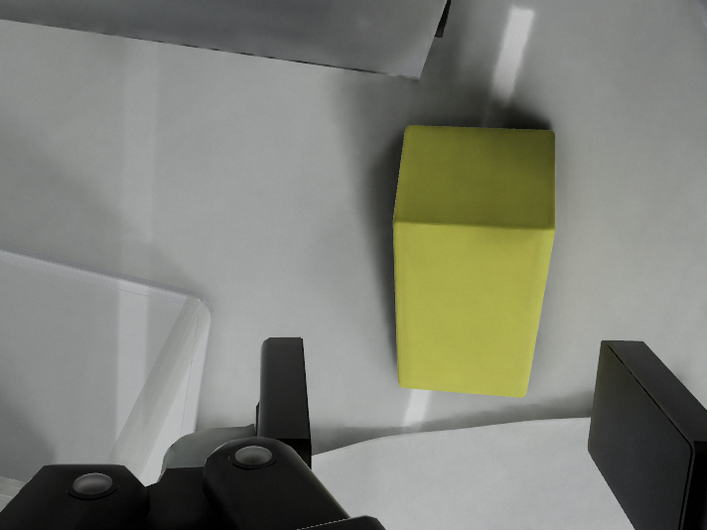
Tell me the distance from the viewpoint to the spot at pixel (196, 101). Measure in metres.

Approximately 0.211 m

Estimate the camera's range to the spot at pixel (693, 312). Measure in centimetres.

Approximately 22.1 cm

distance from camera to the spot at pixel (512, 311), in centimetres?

Approximately 20.9 cm

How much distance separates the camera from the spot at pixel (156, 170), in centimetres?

Approximately 22.0 cm

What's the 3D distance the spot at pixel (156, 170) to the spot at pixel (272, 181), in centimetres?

Approximately 2.6 cm

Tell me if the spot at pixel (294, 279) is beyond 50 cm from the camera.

Nope

